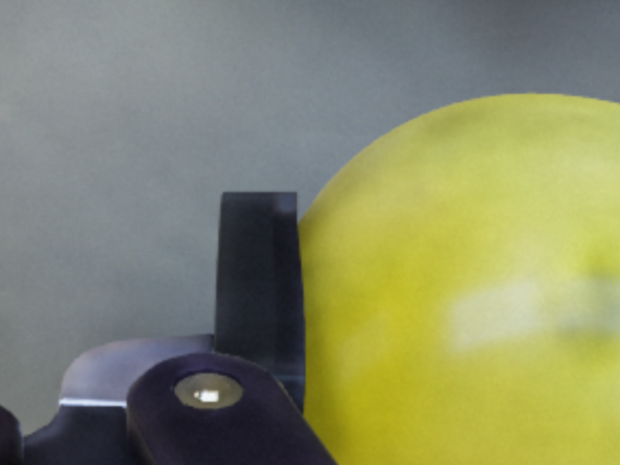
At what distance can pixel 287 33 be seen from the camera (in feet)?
0.710

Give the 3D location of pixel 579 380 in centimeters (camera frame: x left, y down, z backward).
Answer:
(-2.3, 1.2, -14.2)

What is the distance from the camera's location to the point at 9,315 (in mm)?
259

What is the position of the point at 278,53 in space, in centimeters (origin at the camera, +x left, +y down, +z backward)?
(0.4, -2.3, -21.9)

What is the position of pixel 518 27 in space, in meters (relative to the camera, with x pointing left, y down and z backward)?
(-0.026, -0.026, -0.214)

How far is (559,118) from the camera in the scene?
0.157 meters

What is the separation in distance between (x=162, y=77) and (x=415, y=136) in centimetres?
7.0

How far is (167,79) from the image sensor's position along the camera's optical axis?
223mm

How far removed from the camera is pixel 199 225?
243 millimetres

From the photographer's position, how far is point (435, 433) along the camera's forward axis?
0.144m

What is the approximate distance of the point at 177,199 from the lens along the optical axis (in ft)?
0.785

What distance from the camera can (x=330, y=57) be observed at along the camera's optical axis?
219 millimetres

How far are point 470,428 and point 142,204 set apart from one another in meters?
0.106

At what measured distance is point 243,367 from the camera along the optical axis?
12.6 cm

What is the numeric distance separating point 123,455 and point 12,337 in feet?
0.464
